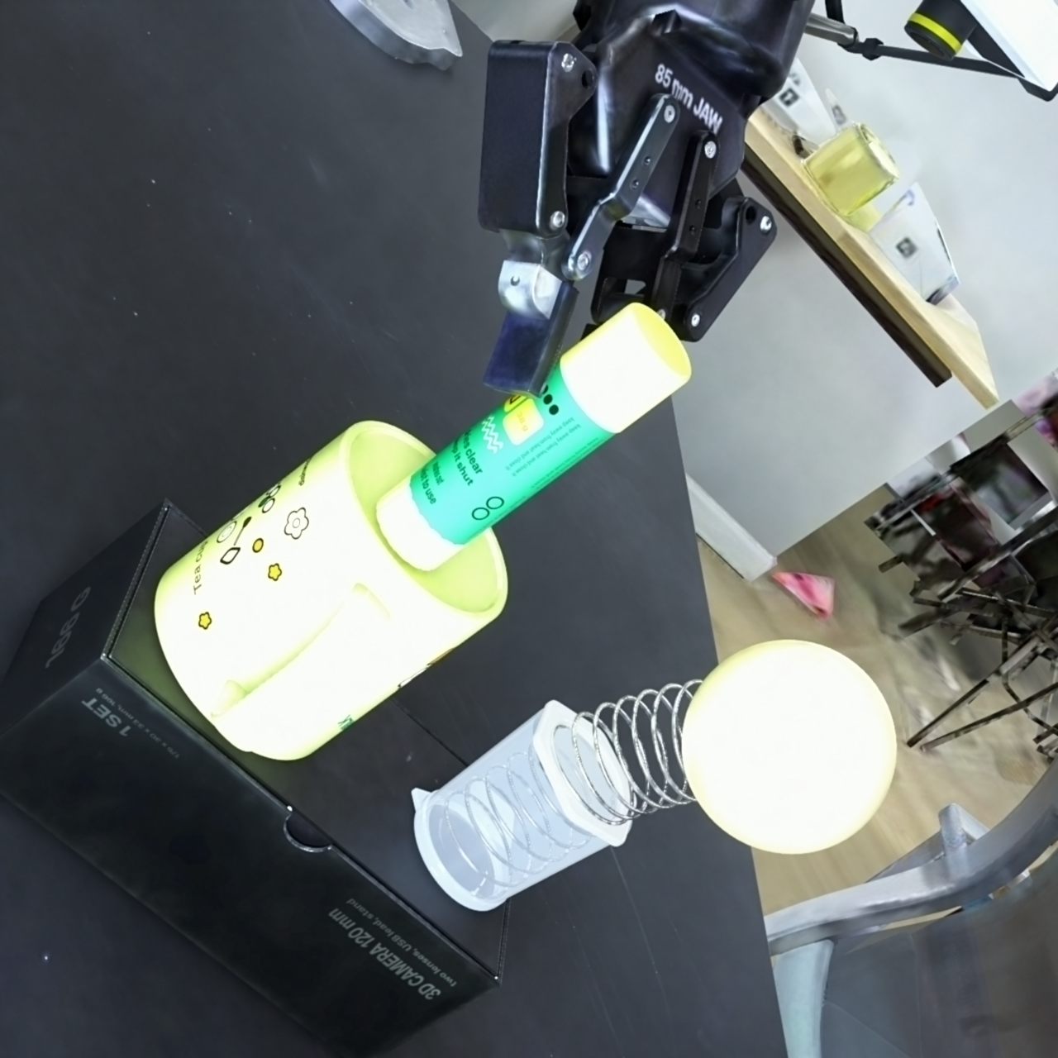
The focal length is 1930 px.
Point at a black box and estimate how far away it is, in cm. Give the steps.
Location: (150, 800)
Edge pixels: (47, 596), (414, 1036)
Size in the image = √((414 − 47)² + (1036 − 596)²) = 573 px
Actual size ≈ 21.8 cm
Depth = focal length × actual size ÷ size in the image = 1930 × 21.8 ÷ 573 = 73.4 cm
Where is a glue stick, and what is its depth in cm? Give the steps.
Location: (429, 503)
Edge pixels: (462, 434), (517, 506)
Size in the image = √((517 − 462)² + (506 − 434)²) = 91 px
Actual size ≈ 3.0 cm
Depth = focal length × actual size ÷ size in the image = 1930 × 3.0 ÷ 91 = 63.6 cm
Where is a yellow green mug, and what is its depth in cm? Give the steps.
Location: (288, 620)
Edge pixels: (255, 500), (398, 689)
Size in the image = √((398 − 255)² + (689 − 500)²) = 237 px
Actual size ≈ 8.2 cm
Depth = focal length × actual size ÷ size in the image = 1930 × 8.2 ÷ 237 = 66.8 cm
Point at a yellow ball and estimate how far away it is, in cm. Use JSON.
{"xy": [791, 707], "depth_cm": 63.8}
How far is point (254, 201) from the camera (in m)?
1.110
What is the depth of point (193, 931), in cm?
71.6
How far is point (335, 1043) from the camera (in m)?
0.744
